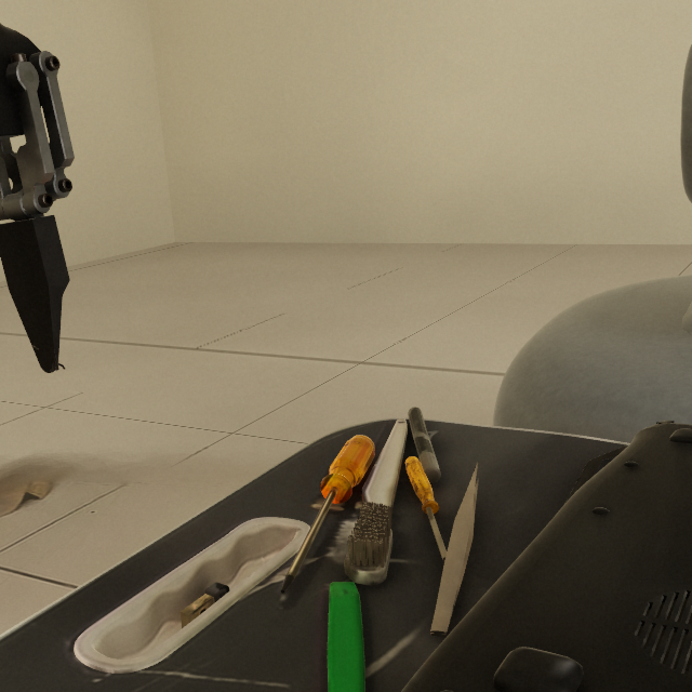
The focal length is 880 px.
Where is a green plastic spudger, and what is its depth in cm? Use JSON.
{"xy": [350, 673], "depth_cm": 26.3}
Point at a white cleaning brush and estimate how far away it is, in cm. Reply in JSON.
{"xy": [376, 500], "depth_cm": 37.6}
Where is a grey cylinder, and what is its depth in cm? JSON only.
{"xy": [429, 465], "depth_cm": 40.3}
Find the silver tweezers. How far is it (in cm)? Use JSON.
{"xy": [458, 536], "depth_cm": 33.3}
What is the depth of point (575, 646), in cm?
22.2
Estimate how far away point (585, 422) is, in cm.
58.2
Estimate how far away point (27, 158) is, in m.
0.33
